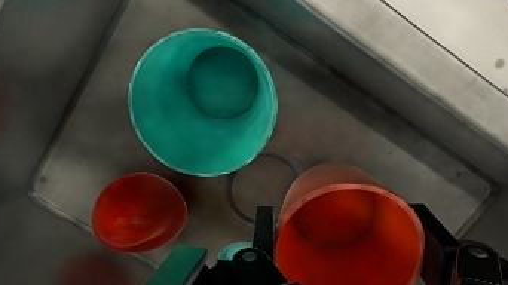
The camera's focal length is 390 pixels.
Prompt: gripper aperture needed for the teal cup at pixel [216, 116], in m? Roughly is fine. Answer in a sentence.
Response: Measured across, the teal cup at pixel [216, 116] comes to 0.05 m.

Prompt: Grasp planning: width of the red toy tomato at pixel [128, 215], in m? Roughly is fine. Answer in a sentence.
Response: To grasp the red toy tomato at pixel [128, 215], the gripper must open about 0.04 m.

Prompt: Between the red toy tomato at pixel [128, 215] and the teal cup at pixel [216, 116], what's the distance, in m? Roughly is fine. Answer in a sentence.
Response: The actual distance between the red toy tomato at pixel [128, 215] and the teal cup at pixel [216, 116] is close to 0.06 m.

Prompt: please estimate depth for the teal cup at pixel [216, 116]
Give it in m. Roughly is fine. Answer in a sentence.
Response: The teal cup at pixel [216, 116] is at a depth of 0.19 m.

